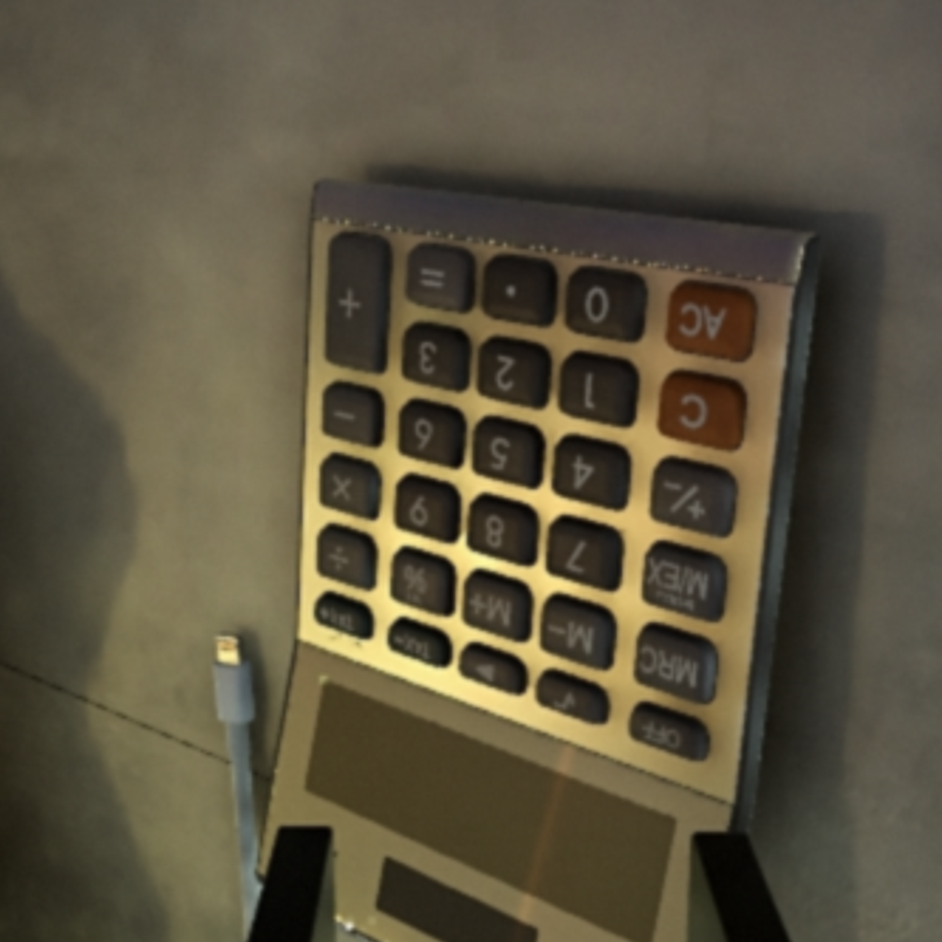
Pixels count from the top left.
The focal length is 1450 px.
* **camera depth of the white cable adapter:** 319 mm
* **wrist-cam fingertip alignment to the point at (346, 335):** left: 27 mm / up: 64 mm
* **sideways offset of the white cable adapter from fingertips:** left: 54 mm
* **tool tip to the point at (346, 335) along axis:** 86 mm
